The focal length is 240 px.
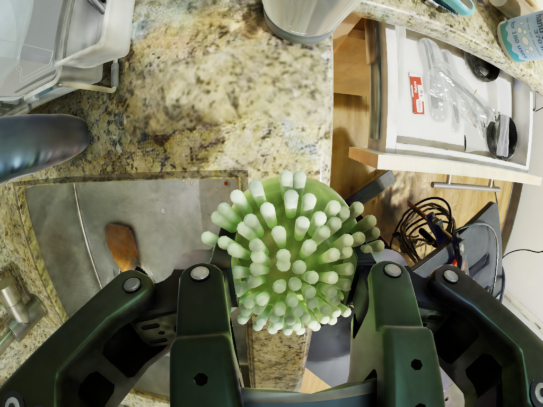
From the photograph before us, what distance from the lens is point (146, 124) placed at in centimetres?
21.5

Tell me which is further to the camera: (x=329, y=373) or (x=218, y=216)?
(x=329, y=373)

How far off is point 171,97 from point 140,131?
4.9cm

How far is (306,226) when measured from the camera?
64 millimetres

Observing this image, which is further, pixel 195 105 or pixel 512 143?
pixel 512 143

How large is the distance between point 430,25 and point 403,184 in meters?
1.056

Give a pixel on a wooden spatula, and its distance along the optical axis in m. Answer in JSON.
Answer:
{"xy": [125, 240], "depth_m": 0.422}

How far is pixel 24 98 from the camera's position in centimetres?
11.4

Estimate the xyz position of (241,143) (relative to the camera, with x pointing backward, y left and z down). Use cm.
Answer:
(-22.3, 2.9, -5.8)

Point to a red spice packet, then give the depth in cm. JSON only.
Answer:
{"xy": [419, 87], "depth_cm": 31.0}

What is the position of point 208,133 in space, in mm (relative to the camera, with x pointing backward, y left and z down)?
(-220, 61, -68)

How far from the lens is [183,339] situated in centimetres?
3.8

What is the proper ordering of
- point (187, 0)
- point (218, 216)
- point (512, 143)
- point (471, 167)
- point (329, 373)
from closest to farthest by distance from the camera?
point (218, 216), point (187, 0), point (471, 167), point (512, 143), point (329, 373)

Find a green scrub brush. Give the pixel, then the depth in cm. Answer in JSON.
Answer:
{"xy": [279, 262], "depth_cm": 6.6}

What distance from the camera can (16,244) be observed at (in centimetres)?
26.2

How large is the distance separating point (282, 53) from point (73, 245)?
0.530 meters

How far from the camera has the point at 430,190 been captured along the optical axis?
1.117m

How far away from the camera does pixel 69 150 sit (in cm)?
18.1

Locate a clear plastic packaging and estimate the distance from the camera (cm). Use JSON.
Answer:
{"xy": [443, 77], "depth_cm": 29.0}

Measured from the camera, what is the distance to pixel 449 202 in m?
1.138

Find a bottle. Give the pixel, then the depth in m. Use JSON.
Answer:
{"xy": [70, 135], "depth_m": 0.179}

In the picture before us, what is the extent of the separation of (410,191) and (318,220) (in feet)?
4.211
